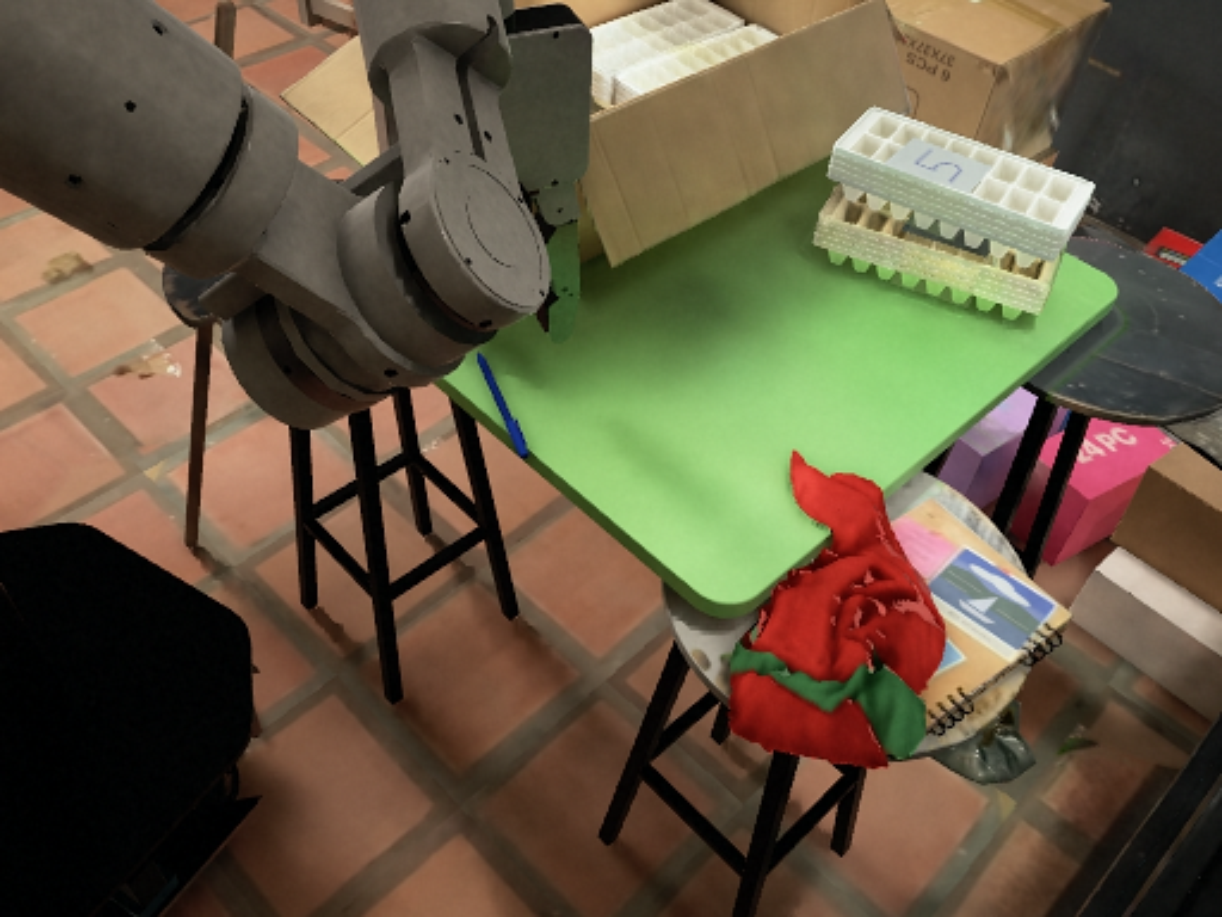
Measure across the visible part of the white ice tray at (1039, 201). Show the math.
Real span ~ 9.8 cm
Opposite edges: (984, 176), (1081, 210)
Apparent span = sqrt((1081 - 984)**2 + (210 - 176)**2) = 103 px
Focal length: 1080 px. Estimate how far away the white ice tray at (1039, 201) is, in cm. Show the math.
Depth = focal length * real span / apparent span = 1080 * 9.8 / 103 = 102.8 cm
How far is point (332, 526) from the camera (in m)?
1.764
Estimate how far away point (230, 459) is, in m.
1.852
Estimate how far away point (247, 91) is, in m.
0.449
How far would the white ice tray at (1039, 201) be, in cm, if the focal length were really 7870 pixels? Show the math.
Depth = focal length * real span / apparent span = 7870 * 9.8 / 103 = 748.8 cm
